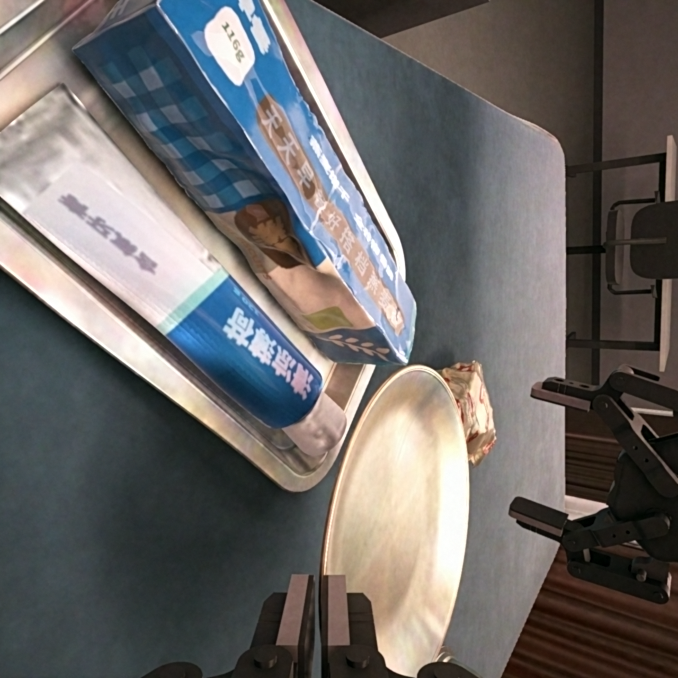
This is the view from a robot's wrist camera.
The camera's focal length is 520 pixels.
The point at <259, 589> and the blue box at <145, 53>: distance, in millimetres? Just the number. 250
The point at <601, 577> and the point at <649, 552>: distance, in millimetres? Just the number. 37
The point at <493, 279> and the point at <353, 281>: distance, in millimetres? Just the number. 360
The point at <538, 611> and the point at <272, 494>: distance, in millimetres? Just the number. 732
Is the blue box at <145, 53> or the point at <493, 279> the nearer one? blue box at <145, 53>
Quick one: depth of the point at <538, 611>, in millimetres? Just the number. 819
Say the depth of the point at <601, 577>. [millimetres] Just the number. 343
